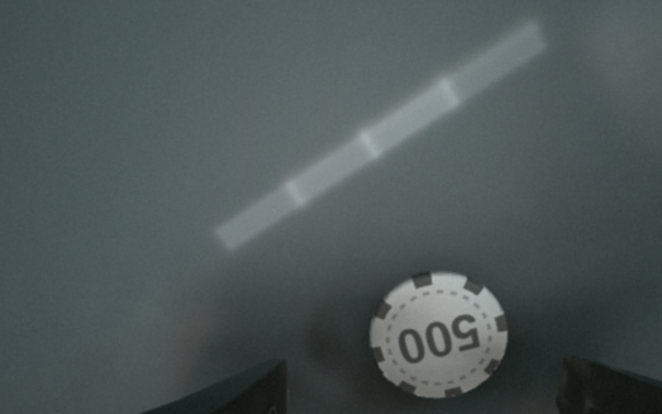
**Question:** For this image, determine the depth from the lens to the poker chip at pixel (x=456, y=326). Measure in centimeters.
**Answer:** That's 9.2 centimetres.

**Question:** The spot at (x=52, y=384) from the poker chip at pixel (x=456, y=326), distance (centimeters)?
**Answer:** Around 12.6 centimetres.

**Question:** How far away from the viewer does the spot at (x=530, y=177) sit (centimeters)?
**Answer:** About 8.7 centimetres from the camera.

